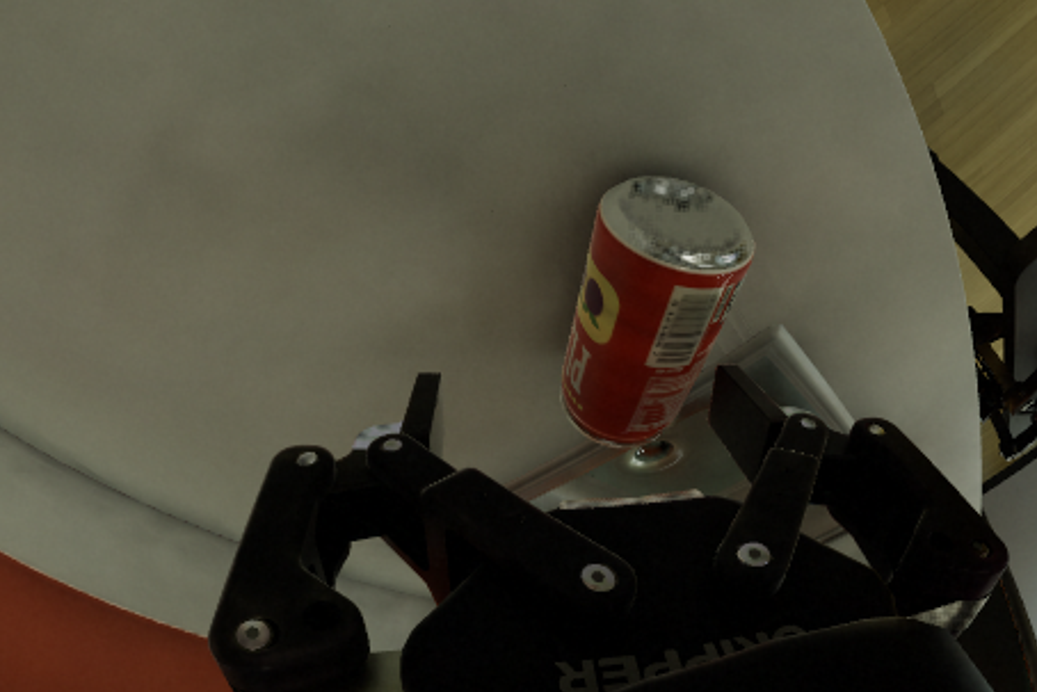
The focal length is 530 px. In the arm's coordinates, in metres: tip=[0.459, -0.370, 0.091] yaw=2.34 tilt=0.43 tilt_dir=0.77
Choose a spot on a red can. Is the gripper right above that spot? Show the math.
Red can: at (626, 314)
Where the gripper would land: (554, 257)
Offset right in the image ≈ 0.018 m
Offset up in the image ≈ 0.016 m (as if seen from straight overhead; perspective puts the point's pixel below the landing spot)
Image right, in the arm's axes = (cos(yaw), sin(yaw)) = (cos(2.34), sin(2.34)) = (-0.696, 0.718)
Image up, in the arm's axes = (-sin(yaw), cos(yaw)) = (-0.718, -0.696)
Move = offset right × image right + offset up × image up = 0.018 × (-0.696, 0.718) + 0.016 × (-0.718, -0.696) = (-0.024, 0.002) m
Target = tip + move = (0.459, -0.370) + (-0.024, 0.002) = (0.435, -0.368) m
Length of the move = √((-0.024)² + 0.002²) = 0.024 m
Lined up (within 0.02 m)? 0.024 ≥ 0.02, so no
